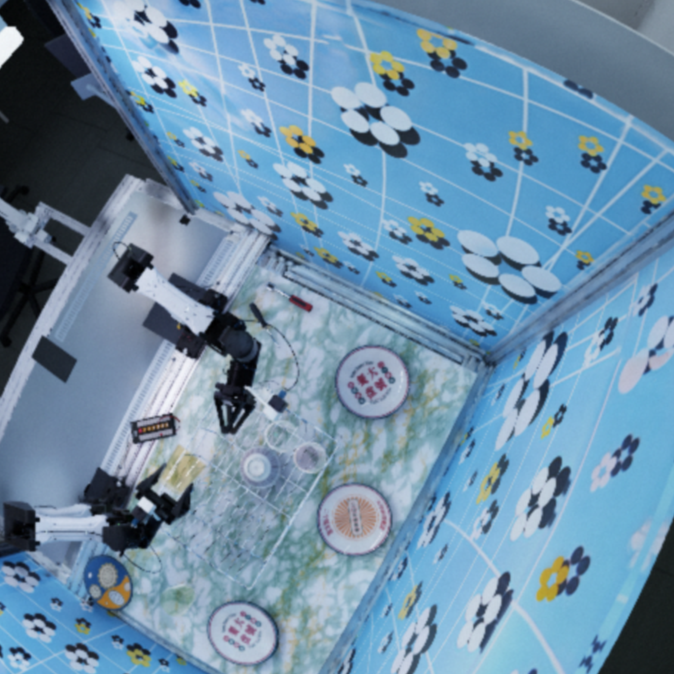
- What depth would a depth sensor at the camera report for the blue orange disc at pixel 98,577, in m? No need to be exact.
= 1.2
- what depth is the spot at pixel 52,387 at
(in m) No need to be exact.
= 1.3
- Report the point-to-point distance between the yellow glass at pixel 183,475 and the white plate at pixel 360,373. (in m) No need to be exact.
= 0.5
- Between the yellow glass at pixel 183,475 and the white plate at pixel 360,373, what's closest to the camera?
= yellow glass
